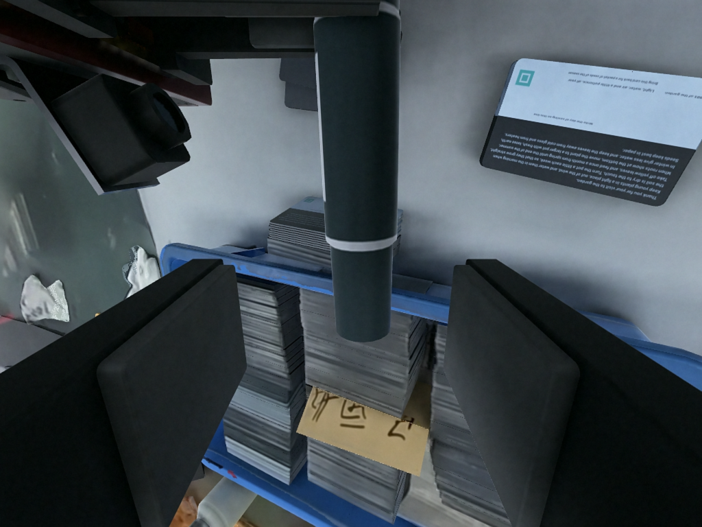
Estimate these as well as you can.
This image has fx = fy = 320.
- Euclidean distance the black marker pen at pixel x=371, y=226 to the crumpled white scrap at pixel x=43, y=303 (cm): 75.6
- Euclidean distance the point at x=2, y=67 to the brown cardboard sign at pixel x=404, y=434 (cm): 25.3
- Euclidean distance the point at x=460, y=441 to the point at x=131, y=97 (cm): 24.4
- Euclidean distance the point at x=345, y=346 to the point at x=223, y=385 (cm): 17.5
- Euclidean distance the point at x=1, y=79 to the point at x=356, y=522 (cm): 37.4
